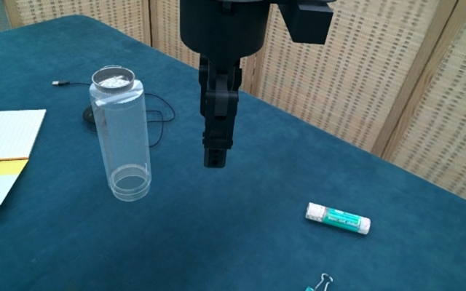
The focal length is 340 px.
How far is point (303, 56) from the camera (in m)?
1.040
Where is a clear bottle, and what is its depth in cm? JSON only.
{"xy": [123, 140], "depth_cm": 45.4}
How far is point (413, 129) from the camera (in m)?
0.932
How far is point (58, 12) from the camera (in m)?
1.076
